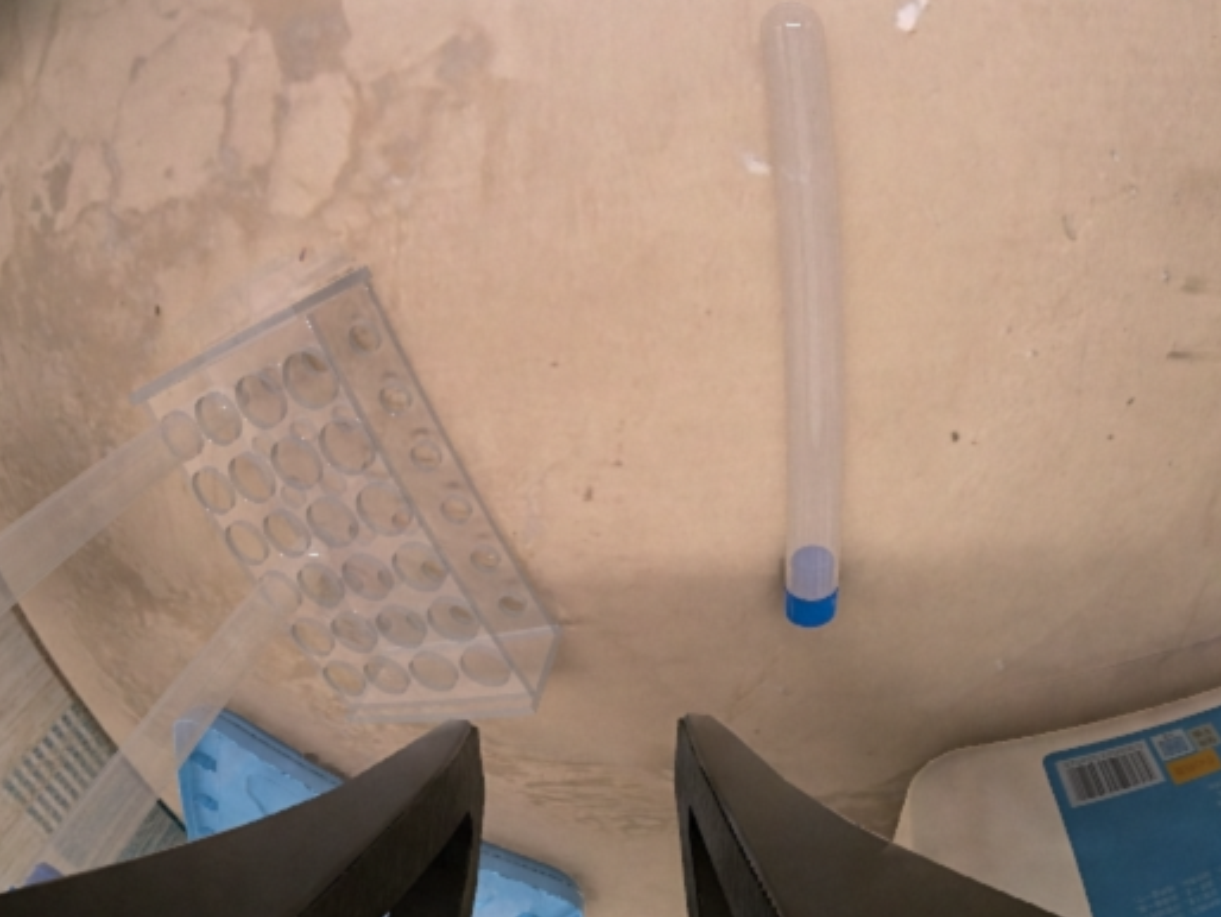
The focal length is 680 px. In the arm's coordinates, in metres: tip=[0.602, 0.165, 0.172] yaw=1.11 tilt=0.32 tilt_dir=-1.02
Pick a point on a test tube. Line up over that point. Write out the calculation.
Test tube: at (813, 264)
Where the gripper would land: (656, 430)
Gap right in the image ≈ 0.035 m
Gap up in the image ≈ 0.051 m
Image right, in the arm's axes = (cos(yaw), sin(yaw)) = (cos(1.11), sin(1.11)) = (0.445, 0.896)
Image up, in the arm's axes = (-sin(yaw), cos(yaw)) = (-0.896, 0.445)
Move = gap right × image right + gap up × image up = 0.035 × (0.445, 0.896) + 0.051 × (-0.896, 0.445) = (-0.030, 0.054) m
New position = tip + move = (0.602, 0.165) + (-0.030, 0.054) = (0.572, 0.219) m
Length of the move = √((-0.030)² + 0.054²) = 0.062 m
Lined up already (within 0.02 m)? 0.062 ≥ 0.02, so no
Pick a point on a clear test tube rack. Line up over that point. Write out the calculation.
Clear test tube rack: at (462, 682)
Where the gripper would land: (656, 430)
Gap right in the image ≈ -0.051 m
Gap up in the image ≈ -0.073 m
Image right, in the arm's axes = (cos(yaw), sin(yaw)) = (cos(1.11), sin(1.11)) = (0.445, 0.896)
Image up, in the arm's axes = (-sin(yaw), cos(yaw)) = (-0.896, 0.445)
Move = gap right × image right + gap up × image up = -0.051 × (0.445, 0.896) + (-0.073) × (-0.896, 0.445) = (0.043, -0.078) m
New position = tip + move = (0.602, 0.165) + (0.043, -0.078) = (0.645, 0.087) m
Length of the move = √(0.043² + (-0.078)²) = 0.089 m
Lined up already (within 0.02 m)? 0.089 ≥ 0.02, so no
